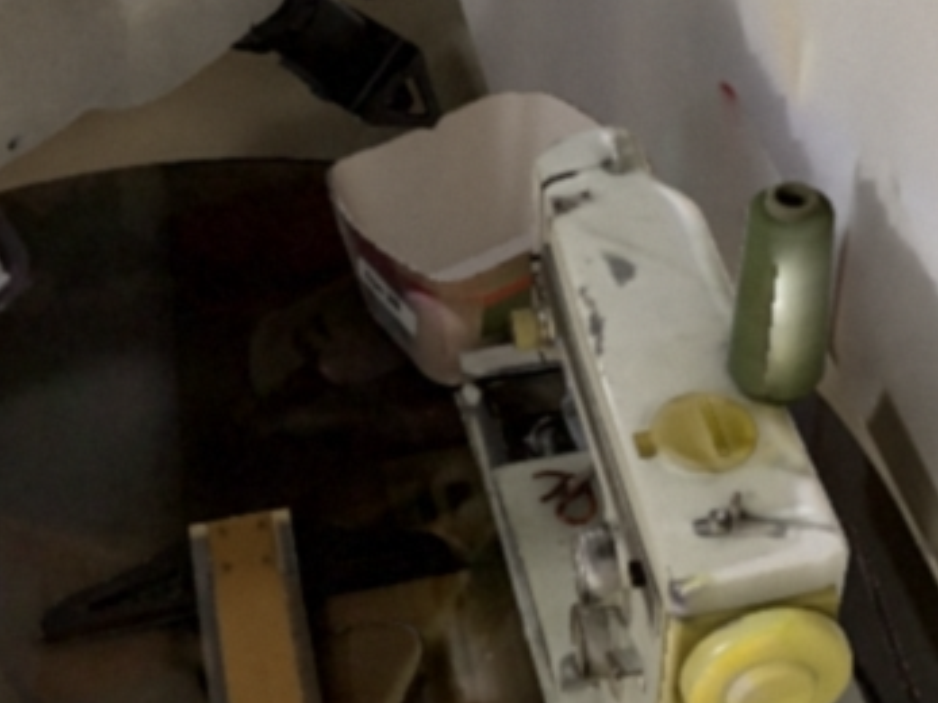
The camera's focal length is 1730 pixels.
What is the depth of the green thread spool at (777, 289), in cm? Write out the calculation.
Real span ≈ 4.6 cm
Opposite edges: (735, 287), (829, 293)
Span in the image = sqrt((829 - 735)^2 + (293 - 287)^2) = 94 px
Distance from the camera = focal length * real span / span in the image = 1730 * 4.6 / 94 = 84.7 cm
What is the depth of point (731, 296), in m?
0.954
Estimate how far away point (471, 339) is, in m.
1.250
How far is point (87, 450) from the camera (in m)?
1.235
